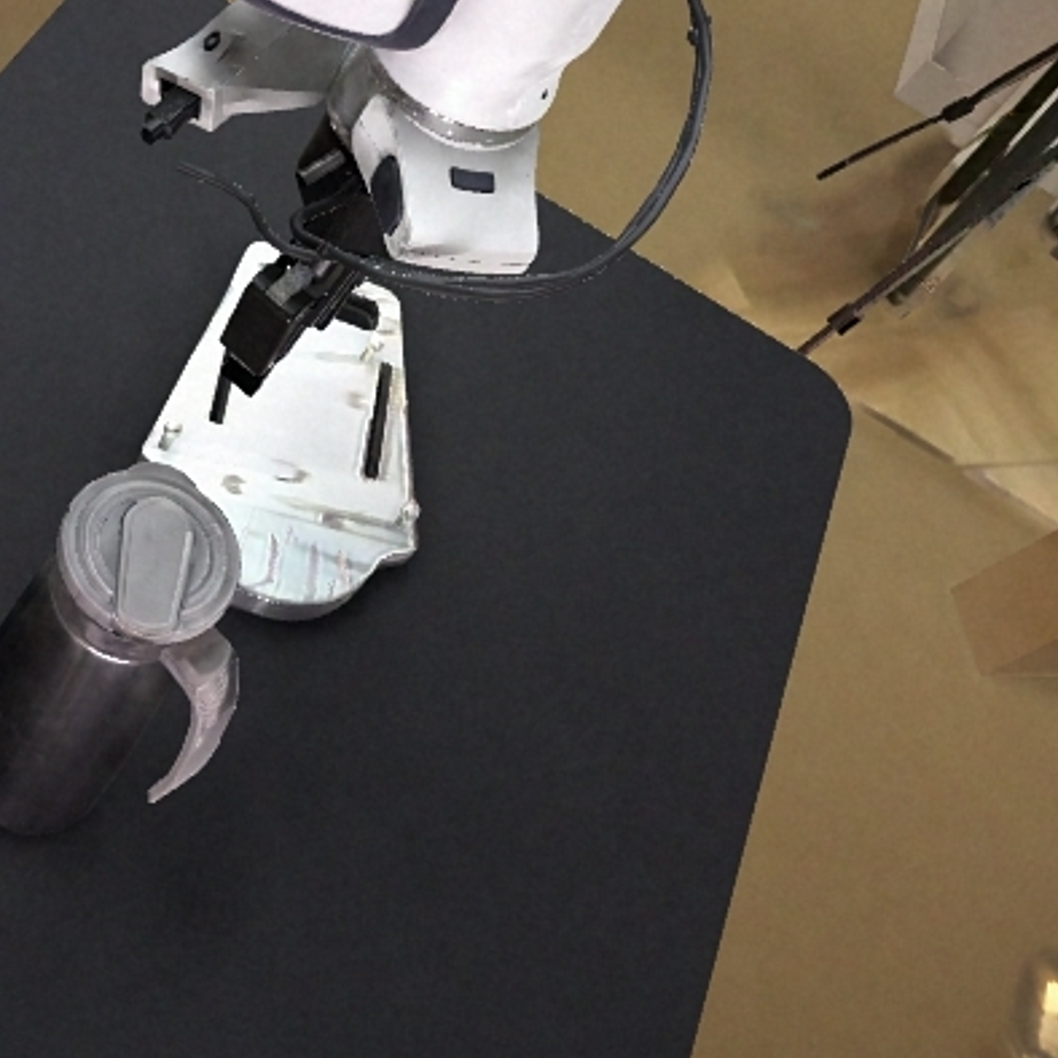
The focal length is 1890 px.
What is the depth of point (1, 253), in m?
1.244
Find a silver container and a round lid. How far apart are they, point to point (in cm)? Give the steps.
Silver container: at (38, 729), depth ≈ 93.5 cm
Round lid: at (130, 557), depth ≈ 86.7 cm
Difference in the image plane ≈ 10.7 cm
Depth difference = 93.5 - 86.7 = 6.8 cm
Distance = √(difference in the image plane² + depth difference²) = √(10.7² + 6.8²) = 12.7 cm
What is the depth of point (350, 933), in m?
1.069
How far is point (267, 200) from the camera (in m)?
1.371
